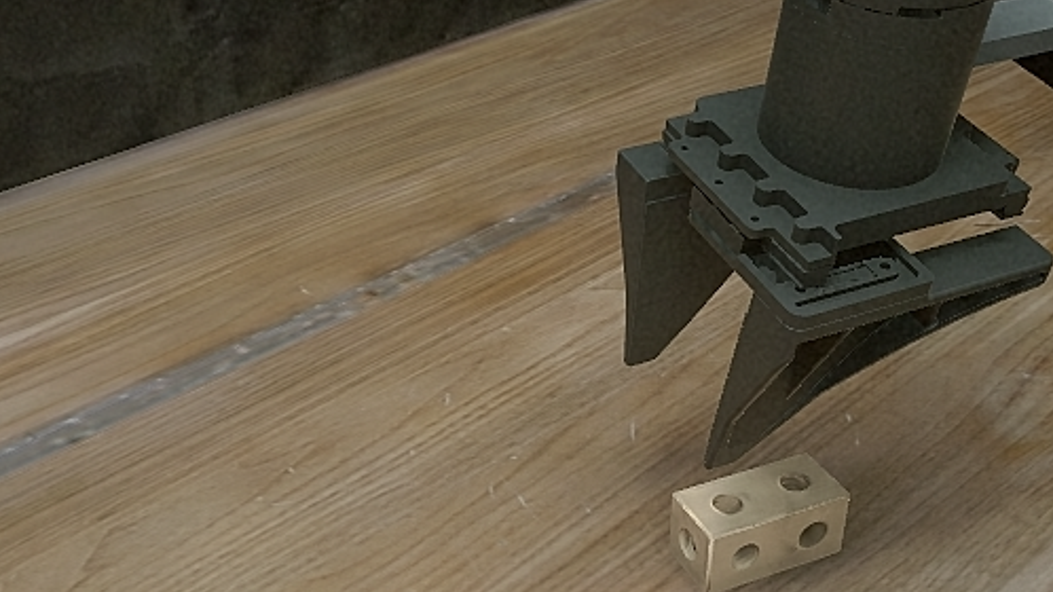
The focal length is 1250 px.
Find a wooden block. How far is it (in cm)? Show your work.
Position in the image: (717, 538)
Edge pixels: (670, 551), (847, 492)
Size in the image = √((847 - 670)² + (551 - 492)²) = 187 px
Actual size ≈ 7.1 cm
Distance from the camera = focal length × actual size / size in the image = 1250 × 7.1 / 187 = 47.5 cm
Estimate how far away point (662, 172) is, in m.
0.411
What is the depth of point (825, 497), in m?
0.472
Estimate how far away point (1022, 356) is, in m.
0.600
